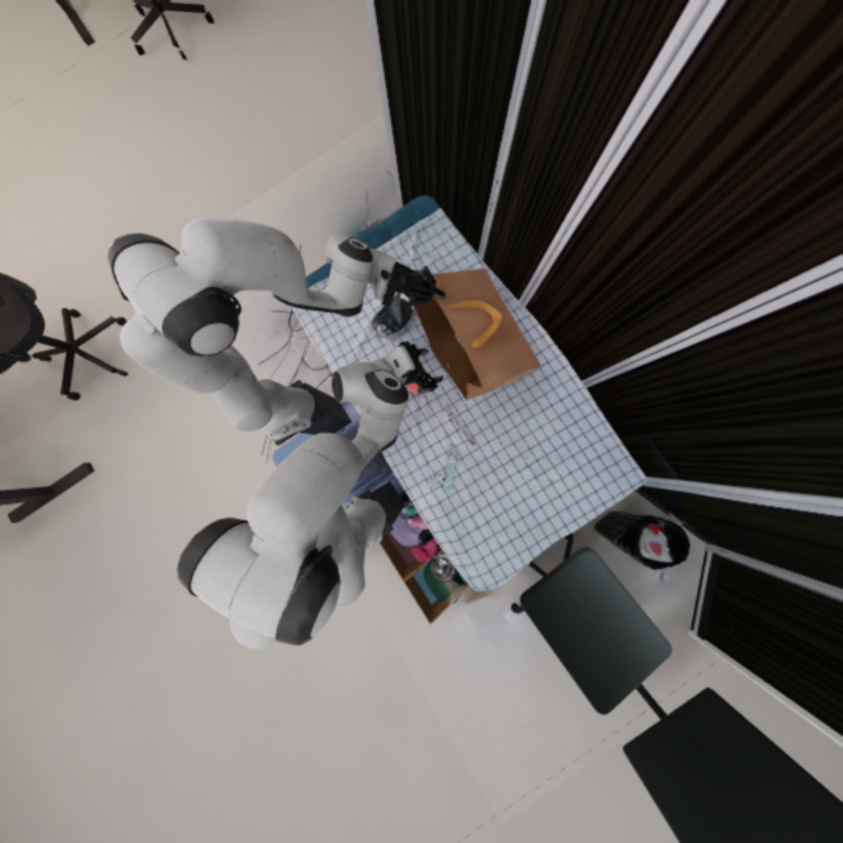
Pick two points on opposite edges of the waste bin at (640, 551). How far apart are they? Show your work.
Physical span ≈ 22.5 cm
Opposite edges: (632, 558), (653, 516)
Span in pixels = √((653 - 632)² + (558 - 516)²) = 47 px
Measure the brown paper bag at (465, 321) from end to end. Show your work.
Physical span ≈ 42.0 cm
Opposite edges: (437, 273), (503, 386)
Span in pixels = √((503 - 437)² + (386 - 273)²) = 131 px
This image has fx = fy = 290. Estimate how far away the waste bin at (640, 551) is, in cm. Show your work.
Depth = focal length × physical span / span in pixels = 290 × 22.5 / 47 = 138.8 cm
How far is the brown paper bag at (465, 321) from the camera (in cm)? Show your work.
Depth = focal length × physical span / span in pixels = 290 × 42.0 / 131 = 93.0 cm
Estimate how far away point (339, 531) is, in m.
0.66
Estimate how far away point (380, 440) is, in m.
0.66
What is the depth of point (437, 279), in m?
0.90
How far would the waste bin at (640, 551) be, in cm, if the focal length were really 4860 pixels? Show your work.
Depth = focal length × physical span / span in pixels = 4860 × 22.5 / 47 = 2326.6 cm
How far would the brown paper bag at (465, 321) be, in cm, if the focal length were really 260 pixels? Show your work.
Depth = focal length × physical span / span in pixels = 260 × 42.0 / 131 = 83.4 cm
